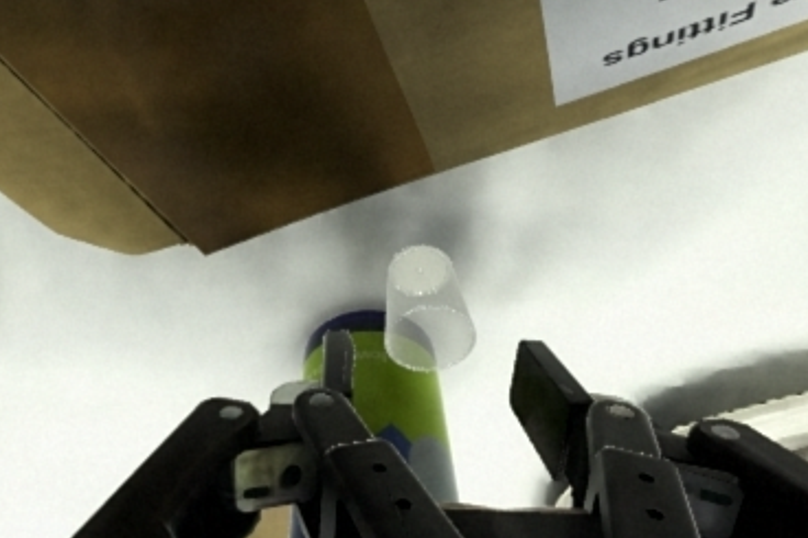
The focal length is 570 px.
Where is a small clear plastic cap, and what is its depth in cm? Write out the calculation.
Location: (420, 317)
Edge pixels: (430, 245), (430, 371)
Apparent size = 371 - 245 = 126 px
True size ≈ 4.1 cm
Distance from the camera = focal length × true size / apparent size = 570 × 4.1 / 126 = 18.5 cm
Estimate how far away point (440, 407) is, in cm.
18.8
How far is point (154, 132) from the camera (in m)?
0.103
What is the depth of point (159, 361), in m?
0.233
